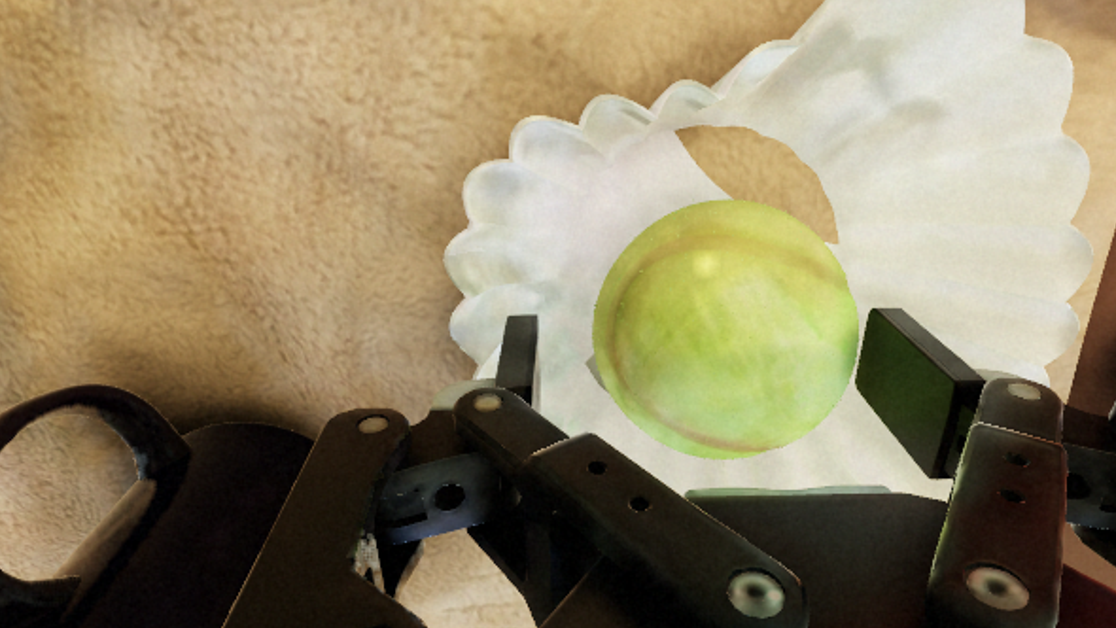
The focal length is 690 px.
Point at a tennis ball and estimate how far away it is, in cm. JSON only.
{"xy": [697, 307], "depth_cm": 14.5}
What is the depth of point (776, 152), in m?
0.187
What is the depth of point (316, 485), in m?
0.097
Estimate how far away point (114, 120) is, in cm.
18.6
